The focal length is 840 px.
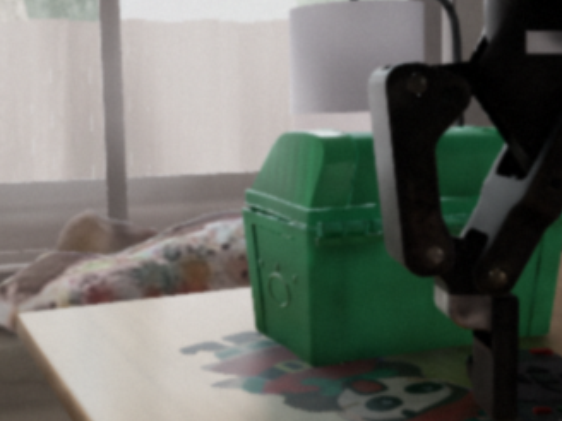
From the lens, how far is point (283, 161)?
1.274ft

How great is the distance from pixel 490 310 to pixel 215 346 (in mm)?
180

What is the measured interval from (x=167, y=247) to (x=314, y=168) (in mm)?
1220

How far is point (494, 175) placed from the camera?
258 millimetres

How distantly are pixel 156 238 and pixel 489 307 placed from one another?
53.94 inches

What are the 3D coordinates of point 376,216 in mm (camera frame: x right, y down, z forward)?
(40, 2, 361)

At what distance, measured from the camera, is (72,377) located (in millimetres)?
353

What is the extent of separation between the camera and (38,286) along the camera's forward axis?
145.5cm

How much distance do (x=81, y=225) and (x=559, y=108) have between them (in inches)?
64.21

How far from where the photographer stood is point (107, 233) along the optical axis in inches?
70.53

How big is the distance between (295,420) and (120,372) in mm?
90

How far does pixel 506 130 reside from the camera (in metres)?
0.250

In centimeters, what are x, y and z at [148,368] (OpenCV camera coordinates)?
(-5.7, 6.8, 36.4)

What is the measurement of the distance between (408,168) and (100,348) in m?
0.215

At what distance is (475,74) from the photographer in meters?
0.238

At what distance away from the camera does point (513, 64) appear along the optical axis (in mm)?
232

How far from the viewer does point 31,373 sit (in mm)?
1453

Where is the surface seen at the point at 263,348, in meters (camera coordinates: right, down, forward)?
(-0.009, 0.064, 0.393)
